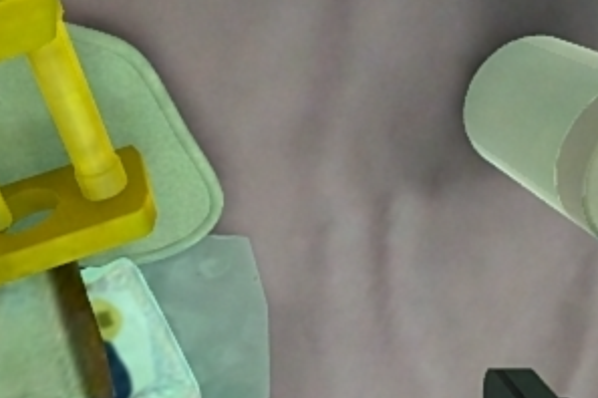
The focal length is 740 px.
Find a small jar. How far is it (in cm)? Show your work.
Position in the image: (528, 95)
Endpoints: (504, 172), (587, 48)
Size in the image = sqrt((587 - 504)^2 + (172 - 48)^2) = 149 px
Actual size ≈ 4.8 cm
Depth = focal length * actual size / size in the image = 740 * 4.8 / 149 = 23.8 cm
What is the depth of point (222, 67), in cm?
24.8
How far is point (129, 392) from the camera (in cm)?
27.0
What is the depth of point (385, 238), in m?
0.284
